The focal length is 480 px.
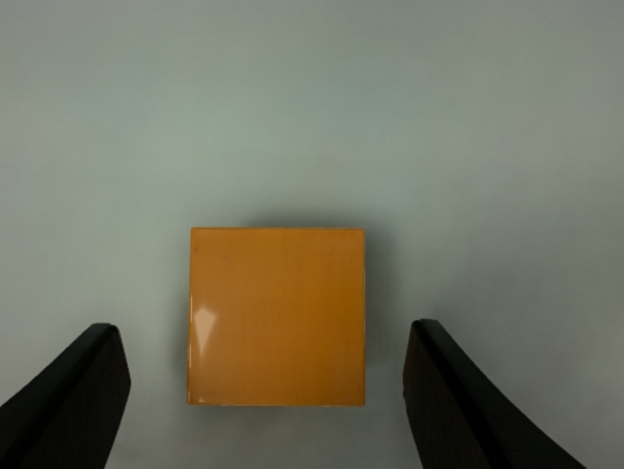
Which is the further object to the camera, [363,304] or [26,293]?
[26,293]

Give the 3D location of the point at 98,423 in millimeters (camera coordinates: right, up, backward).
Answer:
(-45, -40, -99)

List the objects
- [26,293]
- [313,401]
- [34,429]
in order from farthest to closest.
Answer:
1. [26,293]
2. [313,401]
3. [34,429]

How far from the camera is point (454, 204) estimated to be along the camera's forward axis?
150 millimetres

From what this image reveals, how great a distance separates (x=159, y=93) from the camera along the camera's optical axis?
0.15 meters

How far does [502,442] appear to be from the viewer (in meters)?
0.08

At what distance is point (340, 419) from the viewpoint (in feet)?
0.47

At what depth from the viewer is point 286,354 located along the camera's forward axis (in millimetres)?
107

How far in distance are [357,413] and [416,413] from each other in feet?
0.13

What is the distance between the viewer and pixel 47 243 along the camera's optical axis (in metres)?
0.14

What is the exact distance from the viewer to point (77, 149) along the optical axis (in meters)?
0.15

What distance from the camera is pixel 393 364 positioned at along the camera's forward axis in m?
0.15

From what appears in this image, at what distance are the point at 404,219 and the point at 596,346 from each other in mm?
68

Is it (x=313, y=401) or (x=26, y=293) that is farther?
(x=26, y=293)

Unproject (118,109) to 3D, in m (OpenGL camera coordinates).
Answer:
(-0.061, 0.039, -0.149)

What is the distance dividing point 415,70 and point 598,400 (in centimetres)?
11.3

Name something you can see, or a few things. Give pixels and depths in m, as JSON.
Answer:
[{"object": "orange block", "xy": [308, 293], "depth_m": 0.108}]

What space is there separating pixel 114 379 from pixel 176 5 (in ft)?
0.38
